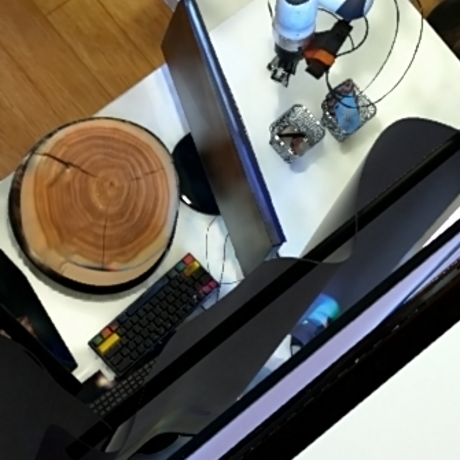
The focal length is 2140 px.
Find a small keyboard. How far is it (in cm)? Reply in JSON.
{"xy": [146, 334], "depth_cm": 452.7}
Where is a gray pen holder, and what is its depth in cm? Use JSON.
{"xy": [284, 153], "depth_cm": 469.4}
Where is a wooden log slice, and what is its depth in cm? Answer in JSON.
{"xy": [114, 206], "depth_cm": 455.8}
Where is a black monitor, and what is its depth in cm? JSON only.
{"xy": [231, 170], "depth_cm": 438.2}
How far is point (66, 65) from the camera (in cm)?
547.0
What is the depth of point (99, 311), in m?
4.556
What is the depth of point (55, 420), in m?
2.929
